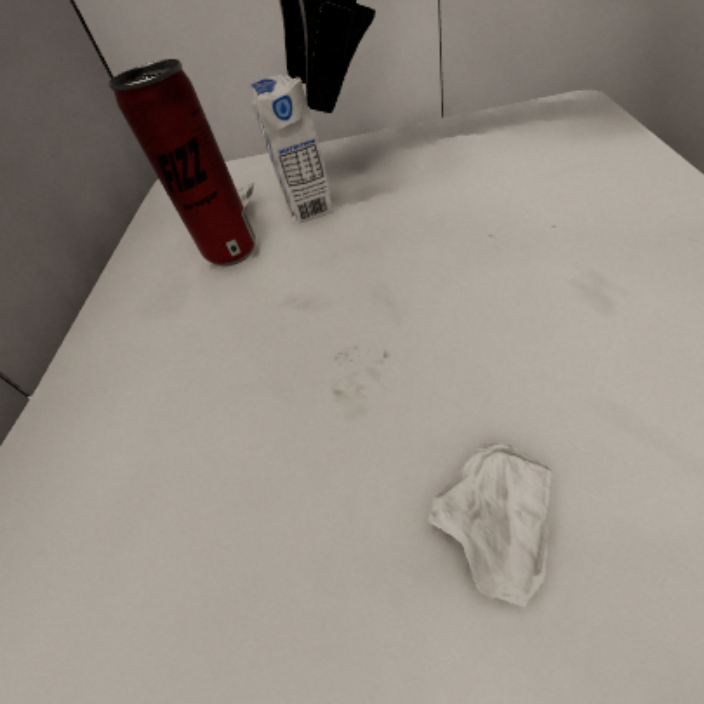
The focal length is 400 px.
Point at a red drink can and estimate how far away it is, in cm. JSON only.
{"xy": [160, 115], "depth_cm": 28.6}
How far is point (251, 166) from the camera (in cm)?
53.1
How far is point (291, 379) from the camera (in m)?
0.286
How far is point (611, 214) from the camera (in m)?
0.342
